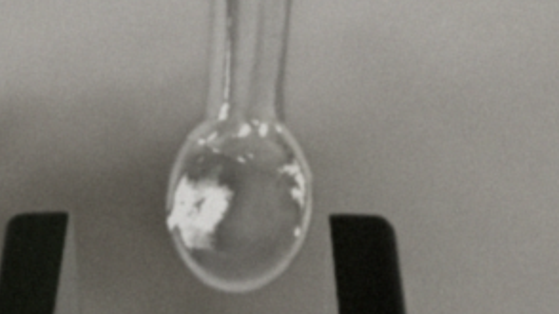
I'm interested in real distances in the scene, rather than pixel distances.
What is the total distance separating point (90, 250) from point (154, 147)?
0.028 metres

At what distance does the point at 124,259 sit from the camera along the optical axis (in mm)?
267

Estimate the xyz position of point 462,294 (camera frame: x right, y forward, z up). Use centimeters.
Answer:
(3.6, 27.4, -2.7)

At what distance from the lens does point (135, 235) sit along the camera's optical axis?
0.264 m

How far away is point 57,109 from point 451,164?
0.071 meters

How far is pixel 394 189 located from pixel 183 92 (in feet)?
0.143

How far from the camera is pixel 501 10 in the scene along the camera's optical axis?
236 mm

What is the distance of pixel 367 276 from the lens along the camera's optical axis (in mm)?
140

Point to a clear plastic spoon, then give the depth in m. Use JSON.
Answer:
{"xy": [219, 181], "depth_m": 0.255}

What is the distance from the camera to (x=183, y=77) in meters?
0.243

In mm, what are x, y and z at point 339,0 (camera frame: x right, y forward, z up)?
(10, 235, 26)

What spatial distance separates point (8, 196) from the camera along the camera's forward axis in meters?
0.258

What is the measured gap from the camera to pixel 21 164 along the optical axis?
9.99 inches

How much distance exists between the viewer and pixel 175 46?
24.0 centimetres
